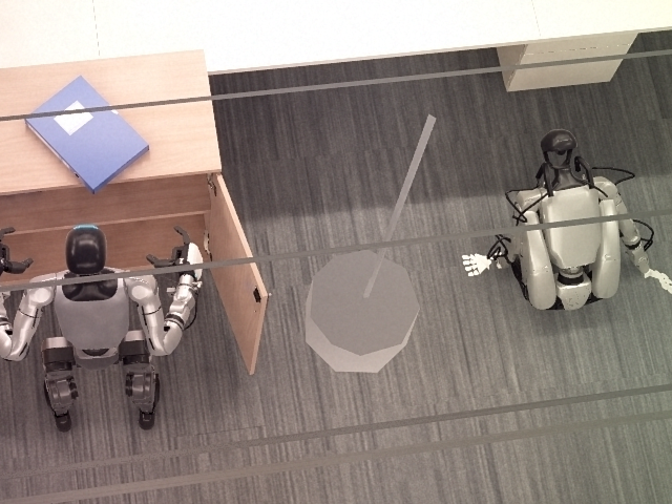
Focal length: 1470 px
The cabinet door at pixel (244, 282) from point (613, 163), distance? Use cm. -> roughly 174 cm
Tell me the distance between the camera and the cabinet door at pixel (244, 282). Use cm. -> roughly 461 cm
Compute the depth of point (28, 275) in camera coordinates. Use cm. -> roughly 513 cm
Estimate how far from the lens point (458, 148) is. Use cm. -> roughly 557 cm
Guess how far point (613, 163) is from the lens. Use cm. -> roughly 561 cm
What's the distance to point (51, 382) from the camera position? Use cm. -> roughly 469 cm
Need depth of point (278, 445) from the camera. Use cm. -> roughly 508 cm
